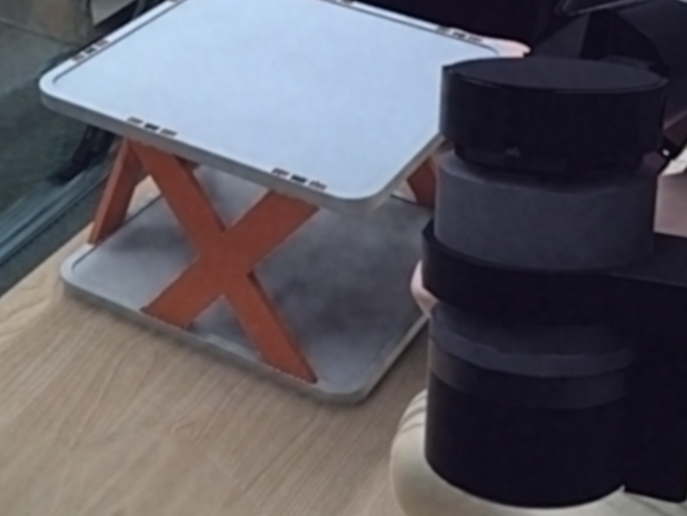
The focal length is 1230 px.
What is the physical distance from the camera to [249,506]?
0.77 metres

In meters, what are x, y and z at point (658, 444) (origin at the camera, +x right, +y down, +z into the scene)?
(0.098, 0.058, 0.383)

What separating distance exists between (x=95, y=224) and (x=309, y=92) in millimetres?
221

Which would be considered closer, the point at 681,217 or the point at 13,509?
the point at 681,217

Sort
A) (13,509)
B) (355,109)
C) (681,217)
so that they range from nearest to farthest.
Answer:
(681,217) < (13,509) < (355,109)

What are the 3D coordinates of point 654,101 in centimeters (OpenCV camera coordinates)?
(9.1, -4.5, 35.4)

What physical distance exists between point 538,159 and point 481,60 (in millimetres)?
56

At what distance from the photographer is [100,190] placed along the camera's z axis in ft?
7.08

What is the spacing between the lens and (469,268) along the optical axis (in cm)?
36.2

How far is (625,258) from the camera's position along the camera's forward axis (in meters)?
0.36

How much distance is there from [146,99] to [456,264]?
1.637 feet

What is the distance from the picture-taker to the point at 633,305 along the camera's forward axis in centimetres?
35.4

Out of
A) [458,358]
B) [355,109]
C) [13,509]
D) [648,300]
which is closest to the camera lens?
[648,300]

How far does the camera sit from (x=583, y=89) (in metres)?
0.34

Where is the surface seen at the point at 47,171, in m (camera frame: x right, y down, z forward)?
(-0.527, -0.154, 2.196)

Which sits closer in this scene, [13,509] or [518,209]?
[518,209]

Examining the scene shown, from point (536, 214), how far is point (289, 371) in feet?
1.67

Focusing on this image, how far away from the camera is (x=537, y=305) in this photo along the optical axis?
355mm

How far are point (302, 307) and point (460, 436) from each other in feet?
1.74

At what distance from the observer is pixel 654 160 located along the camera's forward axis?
0.72 meters

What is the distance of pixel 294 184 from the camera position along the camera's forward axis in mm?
751

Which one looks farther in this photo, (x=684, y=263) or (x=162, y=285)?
(x=162, y=285)
